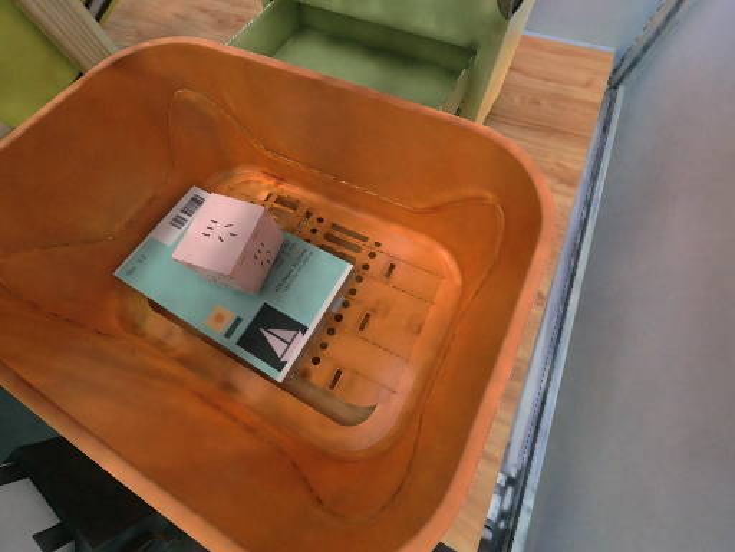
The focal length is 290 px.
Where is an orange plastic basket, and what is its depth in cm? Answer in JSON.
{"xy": [408, 465], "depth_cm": 18.5}
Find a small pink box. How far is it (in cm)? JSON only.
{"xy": [226, 245], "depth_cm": 24.9}
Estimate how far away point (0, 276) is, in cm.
22.4
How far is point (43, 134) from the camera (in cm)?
23.1
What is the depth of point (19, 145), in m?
0.222
